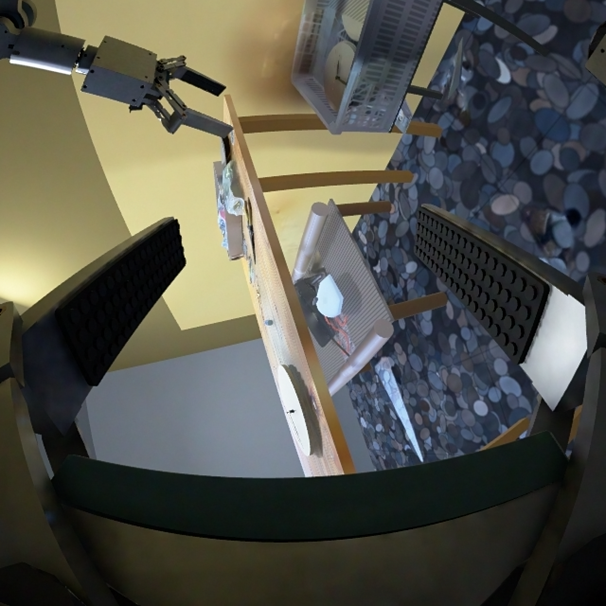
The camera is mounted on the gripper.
**Question:** left shift needed to align gripper with point (x=102, y=44)?
A. No
B. Yes
**Answer:** B.

**Question:** left shift needed to align gripper with point (x=219, y=87)?
A. No
B. Yes
**Answer:** B.

**Question:** left shift needed to align gripper with point (x=110, y=42)?
A. No
B. Yes
**Answer:** B.

**Question:** Would a 300 mm advance of the TCP along its approach vector fall short of point (x=219, y=87)?
A. No
B. Yes
**Answer:** B.

**Question:** Along the gripper's pointing direction, would point (x=102, y=44) lie beyond a 300 mm advance?
A. No
B. Yes
**Answer:** A.

**Question:** Report the depth value at point (x=110, y=42).
A. 216 mm
B. 115 mm
C. 406 mm
D. 764 mm
**Answer:** A.

**Question:** In the camera's picture, would you move the gripper up or down to point at point (x=110, y=42)?
A. up
B. down
**Answer:** A.

